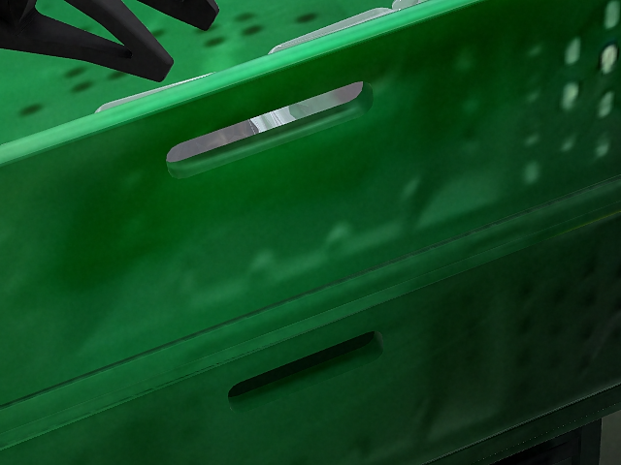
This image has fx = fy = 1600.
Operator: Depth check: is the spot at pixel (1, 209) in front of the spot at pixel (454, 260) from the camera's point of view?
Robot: yes
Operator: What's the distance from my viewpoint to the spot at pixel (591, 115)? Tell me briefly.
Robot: Roughly 93.2 cm from the viewpoint.
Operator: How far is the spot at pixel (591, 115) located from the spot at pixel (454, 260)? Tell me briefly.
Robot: Roughly 12.1 cm.
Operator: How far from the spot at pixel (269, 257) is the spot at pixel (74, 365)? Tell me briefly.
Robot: roughly 12.6 cm
